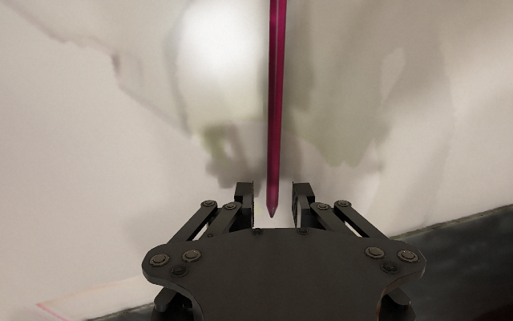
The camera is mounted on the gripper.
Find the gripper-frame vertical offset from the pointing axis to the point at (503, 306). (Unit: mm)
94 millimetres down
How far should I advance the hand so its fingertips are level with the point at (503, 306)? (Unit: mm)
17 millimetres
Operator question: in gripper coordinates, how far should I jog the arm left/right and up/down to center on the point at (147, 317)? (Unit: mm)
86 millimetres left and 108 millimetres down
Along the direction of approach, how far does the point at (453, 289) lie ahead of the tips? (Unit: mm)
14 millimetres
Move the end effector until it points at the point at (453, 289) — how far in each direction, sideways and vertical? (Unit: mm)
120 millimetres right and 76 millimetres down
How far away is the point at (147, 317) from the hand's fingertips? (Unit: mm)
140 millimetres
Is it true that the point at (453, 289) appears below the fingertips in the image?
yes
